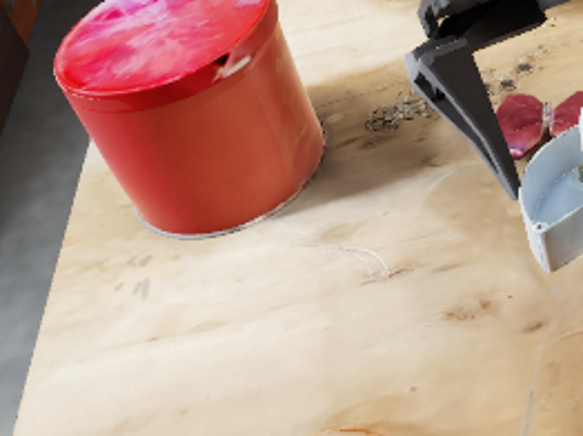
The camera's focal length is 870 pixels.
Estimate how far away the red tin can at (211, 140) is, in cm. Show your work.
Physical size ≈ 13.1 cm
Opposite edges: (109, 168), (315, 112)
Size in the image = √((315 − 109)² + (168 − 112)²) = 213 px
Depth = focal length × physical size / size in the image = 870 × 13.1 / 213 = 53.5 cm
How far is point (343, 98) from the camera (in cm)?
62.5
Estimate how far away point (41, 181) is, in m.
1.925
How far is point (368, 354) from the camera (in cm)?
44.8
